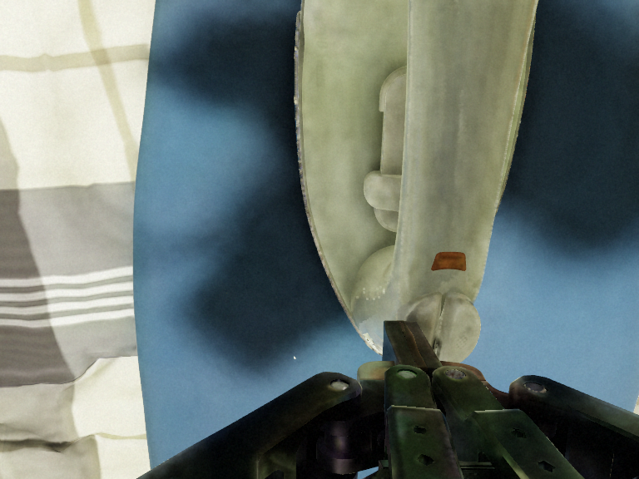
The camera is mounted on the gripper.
**How much distance separates the camera from the point at (567, 470)? Reply in plain English.**
The depth at the point at (567, 470) is 8.3 cm.

**Estimate depth: the point at (465, 425). Reply in plain English.**
The image puts the point at (465, 425) at a depth of 10.3 cm.

**Roughly how far is the point at (149, 418) from the point at (94, 190) in the actual scene? Reply in plain English.**
Straight-line distance, the point at (149, 418) to the point at (94, 190): 16.7 cm.

**What's the camera's distance to the point at (94, 190)? Reply in plain English.**
The depth of the point at (94, 190) is 31.7 cm.

**Am I right that the point at (403, 445) is closer to the camera than the point at (624, 380), or not?**
Yes

